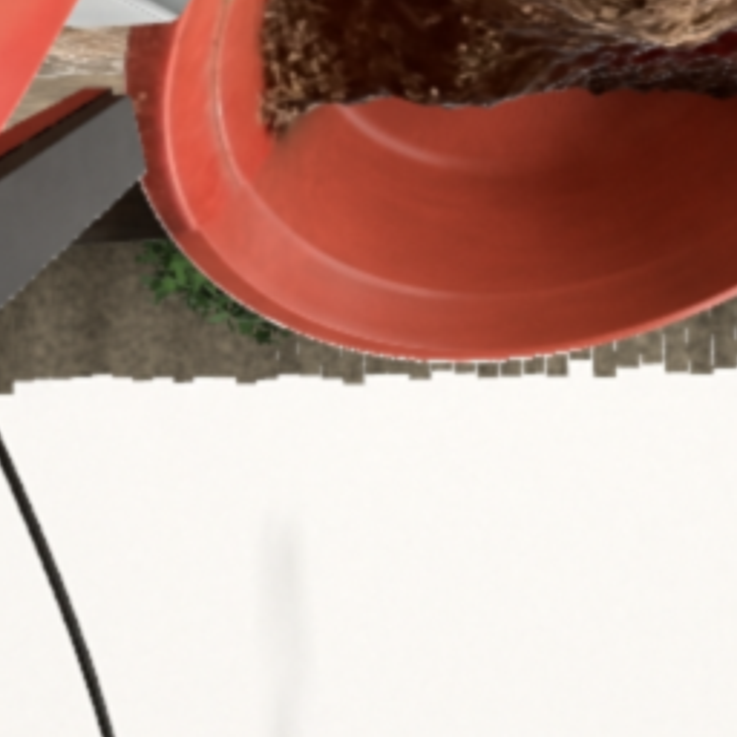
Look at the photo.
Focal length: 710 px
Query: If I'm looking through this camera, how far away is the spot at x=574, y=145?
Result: 830 mm.
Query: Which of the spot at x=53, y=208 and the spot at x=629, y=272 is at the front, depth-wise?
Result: The spot at x=53, y=208.
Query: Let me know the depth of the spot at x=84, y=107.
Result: 90 mm.
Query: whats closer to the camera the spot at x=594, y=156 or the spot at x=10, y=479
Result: The spot at x=10, y=479.
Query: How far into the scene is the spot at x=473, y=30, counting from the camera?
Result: 473 mm.
